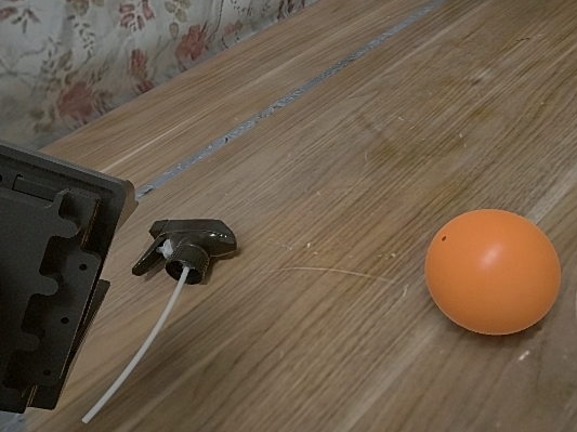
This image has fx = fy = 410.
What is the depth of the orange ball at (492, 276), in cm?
23.1
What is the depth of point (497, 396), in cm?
23.4
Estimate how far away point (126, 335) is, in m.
0.326
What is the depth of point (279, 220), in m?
0.382
